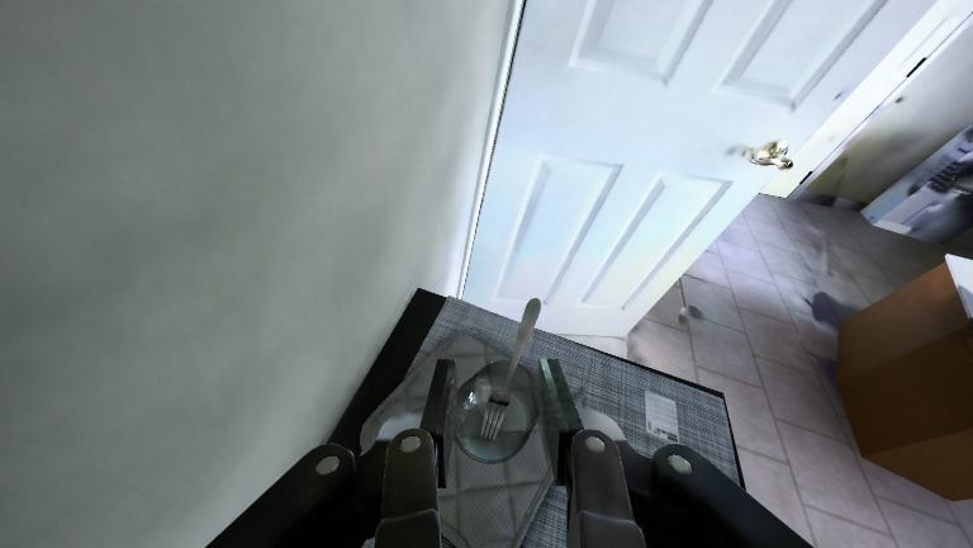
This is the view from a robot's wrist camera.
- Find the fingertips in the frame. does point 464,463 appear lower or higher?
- lower
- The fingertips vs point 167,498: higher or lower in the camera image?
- higher
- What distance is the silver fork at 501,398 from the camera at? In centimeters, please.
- 36.6 centimetres
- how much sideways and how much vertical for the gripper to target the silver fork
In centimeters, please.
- 1.2 centimetres to the right, then 16.8 centimetres down
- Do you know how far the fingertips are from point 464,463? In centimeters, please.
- 28.4 centimetres
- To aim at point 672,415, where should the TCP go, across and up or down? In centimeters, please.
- 25.5 centimetres to the right, then 25.4 centimetres down
